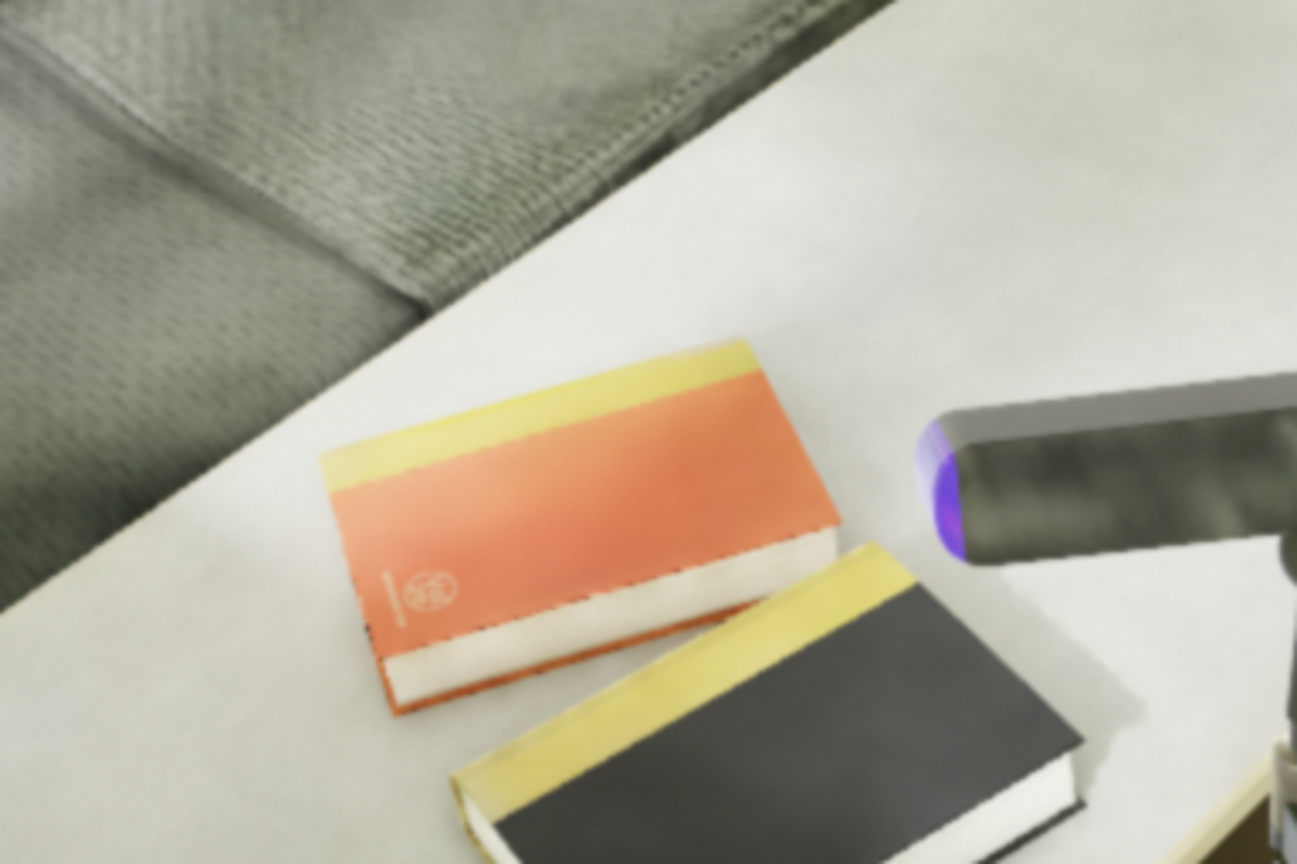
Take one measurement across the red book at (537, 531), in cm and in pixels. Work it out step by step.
True size: about 24.2 cm
Endpoints: (353, 586), (805, 452)
Size in the image = sqrt((805 - 353)^2 + (586 - 452)^2) = 471 px
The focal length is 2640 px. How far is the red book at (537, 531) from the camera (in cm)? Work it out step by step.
Depth = focal length * true size / size in the image = 2640 * 24.2 / 471 = 135.6 cm
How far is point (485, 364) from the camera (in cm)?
151.8
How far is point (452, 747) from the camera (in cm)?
129.4
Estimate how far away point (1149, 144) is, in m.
1.591
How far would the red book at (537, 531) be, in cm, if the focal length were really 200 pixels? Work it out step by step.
Depth = focal length * true size / size in the image = 200 * 24.2 / 471 = 10.3 cm
